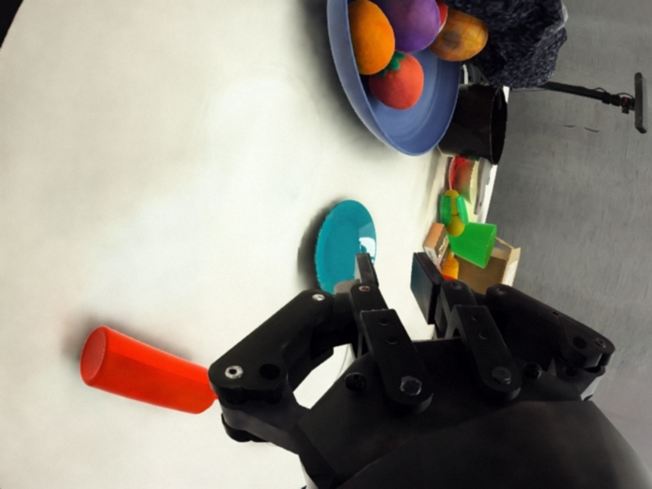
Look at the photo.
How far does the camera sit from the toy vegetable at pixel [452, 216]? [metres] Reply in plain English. The camera is separated from the toy vegetable at pixel [452, 216] by 0.485 metres.
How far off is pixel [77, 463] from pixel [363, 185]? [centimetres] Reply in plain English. A string stretched from pixel [363, 185] to pixel [77, 463] would measure 34.6 centimetres.
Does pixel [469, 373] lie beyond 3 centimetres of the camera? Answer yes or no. yes
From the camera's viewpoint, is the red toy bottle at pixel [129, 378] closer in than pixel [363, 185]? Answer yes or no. yes
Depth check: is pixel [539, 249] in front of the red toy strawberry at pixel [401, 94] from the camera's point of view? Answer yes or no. no
